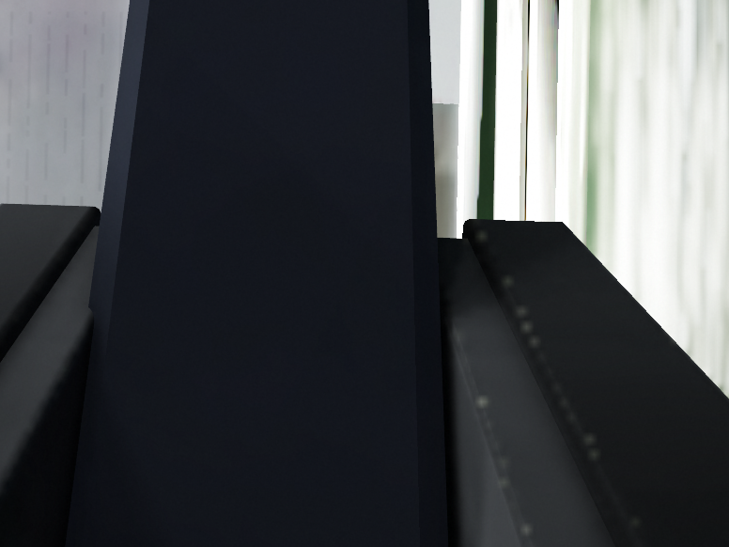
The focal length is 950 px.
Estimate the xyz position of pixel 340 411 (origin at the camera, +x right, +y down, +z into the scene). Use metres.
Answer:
(-0.001, 0.006, 0.045)

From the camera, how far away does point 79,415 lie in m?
0.044

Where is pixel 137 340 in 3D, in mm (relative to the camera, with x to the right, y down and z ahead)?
(-11, 3, 45)

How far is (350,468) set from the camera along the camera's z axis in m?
0.043

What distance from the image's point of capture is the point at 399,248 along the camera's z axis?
4.8 cm

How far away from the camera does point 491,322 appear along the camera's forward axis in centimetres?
4.8

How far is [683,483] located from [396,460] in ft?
0.045

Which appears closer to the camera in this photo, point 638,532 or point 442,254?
point 638,532

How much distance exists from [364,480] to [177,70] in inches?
0.97

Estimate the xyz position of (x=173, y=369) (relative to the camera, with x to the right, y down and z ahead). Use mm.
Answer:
(-9, 5, 45)

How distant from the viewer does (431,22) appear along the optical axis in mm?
552

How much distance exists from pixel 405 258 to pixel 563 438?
1.4cm

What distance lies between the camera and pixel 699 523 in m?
0.032

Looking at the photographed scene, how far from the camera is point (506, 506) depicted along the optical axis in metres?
0.034

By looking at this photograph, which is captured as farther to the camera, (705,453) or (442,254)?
(442,254)

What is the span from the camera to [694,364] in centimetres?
4.3

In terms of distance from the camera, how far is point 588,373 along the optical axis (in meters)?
0.042

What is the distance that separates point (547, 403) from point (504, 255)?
1.6cm
